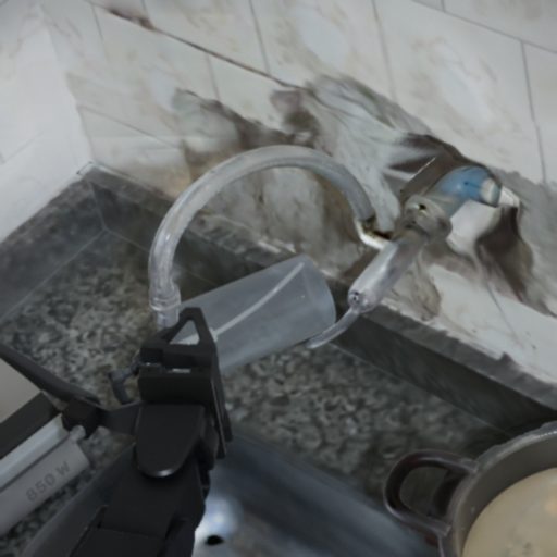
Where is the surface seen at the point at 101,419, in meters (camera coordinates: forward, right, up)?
(1.845, -0.155, -0.124)

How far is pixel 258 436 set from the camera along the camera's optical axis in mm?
2103

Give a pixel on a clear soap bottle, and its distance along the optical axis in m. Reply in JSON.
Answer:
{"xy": [264, 306], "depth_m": 1.887}

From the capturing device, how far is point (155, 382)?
1.804 m

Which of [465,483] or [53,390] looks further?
[53,390]

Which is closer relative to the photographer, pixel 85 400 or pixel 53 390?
pixel 85 400

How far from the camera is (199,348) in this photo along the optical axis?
1.808 meters

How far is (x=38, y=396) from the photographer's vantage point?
208.6 centimetres

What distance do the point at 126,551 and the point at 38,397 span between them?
44.0 cm

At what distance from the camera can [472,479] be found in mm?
1792

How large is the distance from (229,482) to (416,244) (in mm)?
408

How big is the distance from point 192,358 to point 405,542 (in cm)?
34.2

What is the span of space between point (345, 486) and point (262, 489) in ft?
0.467

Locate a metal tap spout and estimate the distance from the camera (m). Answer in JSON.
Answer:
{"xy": [234, 168], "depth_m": 1.740}

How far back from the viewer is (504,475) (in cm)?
182.0

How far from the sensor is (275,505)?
2.156m

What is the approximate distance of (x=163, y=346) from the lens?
71.44 inches

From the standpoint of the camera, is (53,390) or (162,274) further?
(53,390)

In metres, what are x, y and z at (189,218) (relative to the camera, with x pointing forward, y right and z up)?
(1.708, -0.072, 0.049)

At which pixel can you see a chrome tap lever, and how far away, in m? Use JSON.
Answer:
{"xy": [358, 308], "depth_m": 1.883}
